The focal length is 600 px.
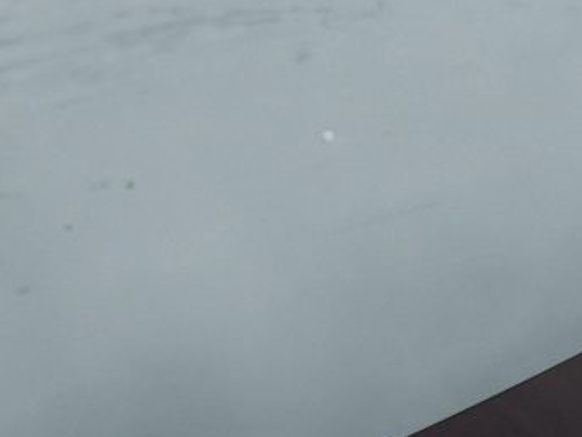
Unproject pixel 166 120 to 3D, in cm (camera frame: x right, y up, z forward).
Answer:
(-8.6, 6.8, 40.4)

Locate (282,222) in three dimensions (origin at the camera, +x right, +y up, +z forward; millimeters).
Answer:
(-7, -3, 470)

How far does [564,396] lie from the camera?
0.874 ft

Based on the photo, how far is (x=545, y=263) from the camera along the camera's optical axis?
61.6 cm

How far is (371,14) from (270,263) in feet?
0.68

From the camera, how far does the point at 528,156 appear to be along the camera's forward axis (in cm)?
54.5

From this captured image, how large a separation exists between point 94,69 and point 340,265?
0.849 ft

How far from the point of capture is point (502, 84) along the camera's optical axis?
1.644 feet

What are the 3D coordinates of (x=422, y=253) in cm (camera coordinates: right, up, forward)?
(12.0, -3.2, 53.9)

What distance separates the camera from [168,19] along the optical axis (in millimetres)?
378

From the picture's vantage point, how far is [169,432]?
0.50 m

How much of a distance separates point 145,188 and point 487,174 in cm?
30.7

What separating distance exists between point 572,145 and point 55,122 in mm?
479

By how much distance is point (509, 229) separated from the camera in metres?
0.57

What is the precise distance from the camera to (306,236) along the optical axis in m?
0.48

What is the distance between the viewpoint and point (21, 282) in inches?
15.79
